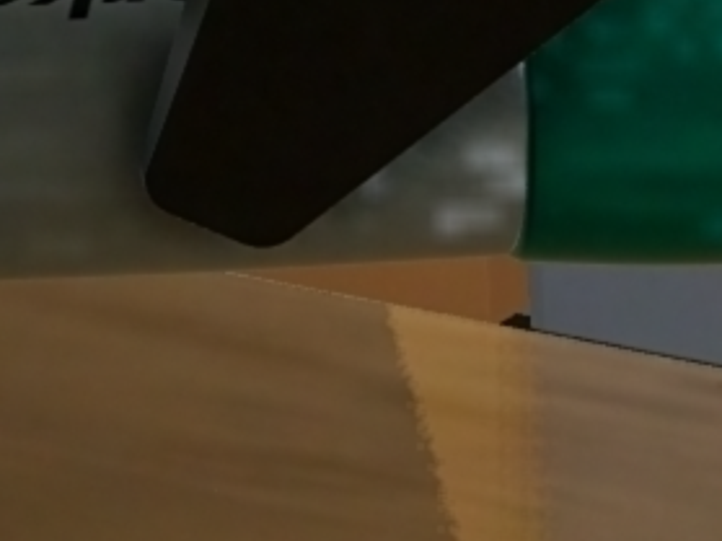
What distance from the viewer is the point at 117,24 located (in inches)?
21.05

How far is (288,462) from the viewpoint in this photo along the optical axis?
1.913 ft

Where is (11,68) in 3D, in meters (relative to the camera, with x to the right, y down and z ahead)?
(-0.024, -0.014, 0.532)

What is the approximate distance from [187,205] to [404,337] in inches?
3.12

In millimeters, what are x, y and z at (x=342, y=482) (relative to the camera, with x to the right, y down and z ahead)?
(-1, 16, 579)

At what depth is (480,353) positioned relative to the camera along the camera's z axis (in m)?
0.603

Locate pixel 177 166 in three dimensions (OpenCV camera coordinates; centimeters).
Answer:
(-1.3, -0.7, 52.8)

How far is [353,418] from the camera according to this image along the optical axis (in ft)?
1.939

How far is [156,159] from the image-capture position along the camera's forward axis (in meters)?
0.528

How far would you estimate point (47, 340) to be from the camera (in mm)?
611

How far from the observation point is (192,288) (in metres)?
0.620

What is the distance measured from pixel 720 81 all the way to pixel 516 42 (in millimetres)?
21

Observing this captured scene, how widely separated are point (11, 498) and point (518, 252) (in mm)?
55

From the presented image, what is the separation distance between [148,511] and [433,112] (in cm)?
6.2

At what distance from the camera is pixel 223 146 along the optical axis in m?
0.527

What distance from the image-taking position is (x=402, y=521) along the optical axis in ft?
1.872
